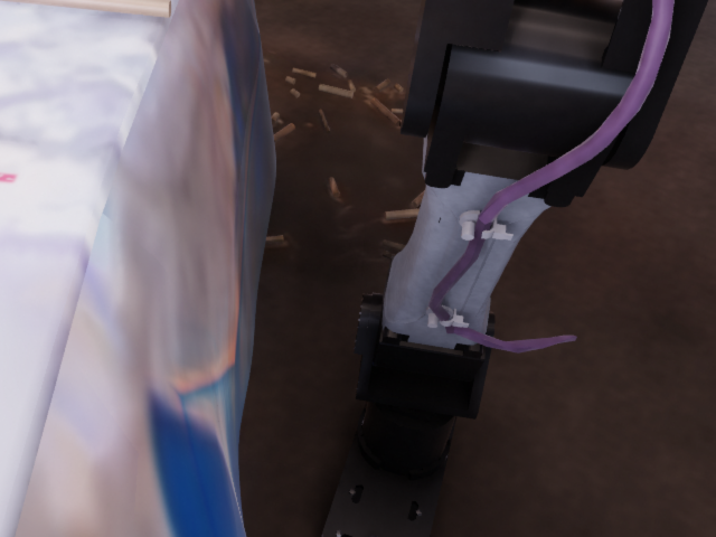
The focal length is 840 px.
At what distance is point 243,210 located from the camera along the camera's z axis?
0.520 metres

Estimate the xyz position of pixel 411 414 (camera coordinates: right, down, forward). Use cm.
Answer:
(3.6, 9.8, 56.6)

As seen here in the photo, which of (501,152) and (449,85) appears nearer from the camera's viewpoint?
(449,85)

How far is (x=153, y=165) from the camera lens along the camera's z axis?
15.49 inches

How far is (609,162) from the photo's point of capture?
32.5cm

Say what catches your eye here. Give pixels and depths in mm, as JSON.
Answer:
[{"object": "printed sheet", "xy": [173, 450], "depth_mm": 324}]

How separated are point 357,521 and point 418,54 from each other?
37.2 centimetres

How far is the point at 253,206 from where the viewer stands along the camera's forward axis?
1.855 ft

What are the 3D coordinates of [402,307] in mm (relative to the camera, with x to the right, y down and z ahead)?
(26, 22, 487)

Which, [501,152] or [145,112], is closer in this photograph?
[501,152]

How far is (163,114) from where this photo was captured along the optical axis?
1.373ft

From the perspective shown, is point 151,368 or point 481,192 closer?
point 151,368

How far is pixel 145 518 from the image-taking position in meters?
0.288

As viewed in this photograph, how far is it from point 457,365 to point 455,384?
0.145 feet

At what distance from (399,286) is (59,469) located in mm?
261

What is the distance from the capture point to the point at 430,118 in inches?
12.36

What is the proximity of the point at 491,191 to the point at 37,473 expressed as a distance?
0.210m

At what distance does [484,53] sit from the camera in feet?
0.982
